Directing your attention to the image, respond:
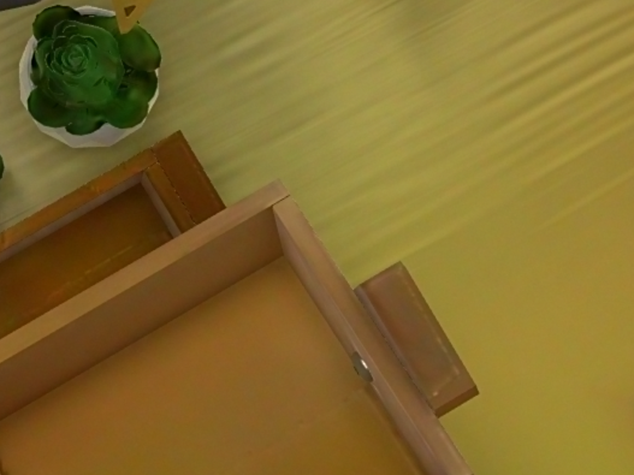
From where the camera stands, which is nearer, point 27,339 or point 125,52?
point 27,339

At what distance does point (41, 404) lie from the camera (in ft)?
3.328

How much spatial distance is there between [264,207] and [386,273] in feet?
0.176

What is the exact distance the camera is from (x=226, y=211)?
0.988m

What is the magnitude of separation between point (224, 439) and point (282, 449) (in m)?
0.019

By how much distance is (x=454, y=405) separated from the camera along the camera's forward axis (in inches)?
37.59

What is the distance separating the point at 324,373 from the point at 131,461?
2.73 inches

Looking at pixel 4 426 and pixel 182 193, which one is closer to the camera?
pixel 4 426

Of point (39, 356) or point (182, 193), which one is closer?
point (39, 356)

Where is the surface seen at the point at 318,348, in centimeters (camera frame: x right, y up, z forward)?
(0.0, -3.7, 101.4)

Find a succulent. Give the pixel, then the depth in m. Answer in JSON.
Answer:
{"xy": [69, 63], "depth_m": 1.282}

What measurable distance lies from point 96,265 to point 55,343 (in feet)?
1.164

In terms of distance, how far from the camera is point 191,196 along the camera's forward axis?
1.305 m

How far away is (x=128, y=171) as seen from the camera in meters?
1.304

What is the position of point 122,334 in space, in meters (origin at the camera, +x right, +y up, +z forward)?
(-0.064, -0.032, 1.009)

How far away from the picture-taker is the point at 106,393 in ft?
3.327

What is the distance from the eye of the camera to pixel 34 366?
0.991 metres

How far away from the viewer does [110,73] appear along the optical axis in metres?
1.293
